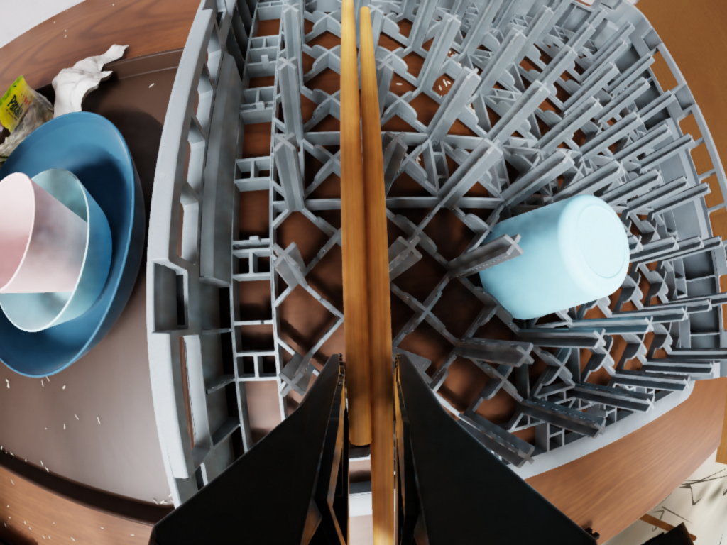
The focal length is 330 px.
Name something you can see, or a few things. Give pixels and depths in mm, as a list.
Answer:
- grey dishwasher rack [681,326]: 258 mm
- white crumpled tissue [86,79]: 187 mm
- wooden chopstick [372,203]: 107 mm

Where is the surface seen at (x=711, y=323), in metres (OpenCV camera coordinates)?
(0.390, 0.057, 0.221)

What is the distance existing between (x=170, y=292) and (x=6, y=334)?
21.0 centimetres

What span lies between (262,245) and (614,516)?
456mm

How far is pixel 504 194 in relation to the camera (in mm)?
232

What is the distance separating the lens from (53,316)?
180 millimetres

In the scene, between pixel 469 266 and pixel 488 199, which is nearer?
pixel 469 266

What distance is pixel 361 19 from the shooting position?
12.7 centimetres

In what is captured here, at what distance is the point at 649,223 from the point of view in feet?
0.805

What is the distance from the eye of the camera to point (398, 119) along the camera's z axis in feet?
0.841

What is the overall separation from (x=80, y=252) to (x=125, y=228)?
0.044m

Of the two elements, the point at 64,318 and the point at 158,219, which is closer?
the point at 158,219

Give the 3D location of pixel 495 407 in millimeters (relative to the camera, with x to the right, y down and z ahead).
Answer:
(102, 105, 229)

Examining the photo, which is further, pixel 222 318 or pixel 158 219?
pixel 222 318

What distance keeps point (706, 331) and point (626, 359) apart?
0.151m

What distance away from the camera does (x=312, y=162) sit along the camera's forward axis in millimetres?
241

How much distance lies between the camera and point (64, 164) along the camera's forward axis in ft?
0.661

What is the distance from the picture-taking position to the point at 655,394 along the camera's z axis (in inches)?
9.57
